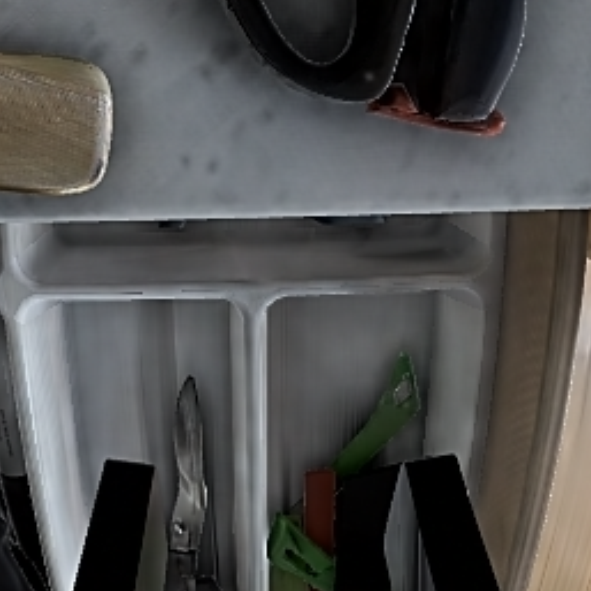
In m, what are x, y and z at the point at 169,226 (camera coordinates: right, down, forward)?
(-0.053, -0.029, 0.271)

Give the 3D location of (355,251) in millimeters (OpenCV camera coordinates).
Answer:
(25, -18, 271)

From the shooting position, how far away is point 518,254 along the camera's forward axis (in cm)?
23.8

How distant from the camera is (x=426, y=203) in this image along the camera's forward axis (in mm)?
124

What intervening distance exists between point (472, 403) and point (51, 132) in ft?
0.706

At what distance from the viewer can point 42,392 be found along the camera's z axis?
0.258 metres

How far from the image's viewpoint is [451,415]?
0.290 meters

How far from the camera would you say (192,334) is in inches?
11.46

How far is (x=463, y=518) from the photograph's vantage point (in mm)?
77

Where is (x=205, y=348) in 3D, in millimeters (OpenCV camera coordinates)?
(-40, 24, 294)

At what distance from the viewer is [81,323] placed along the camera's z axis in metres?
0.284

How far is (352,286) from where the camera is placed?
0.805 ft

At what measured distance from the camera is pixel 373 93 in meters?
0.105
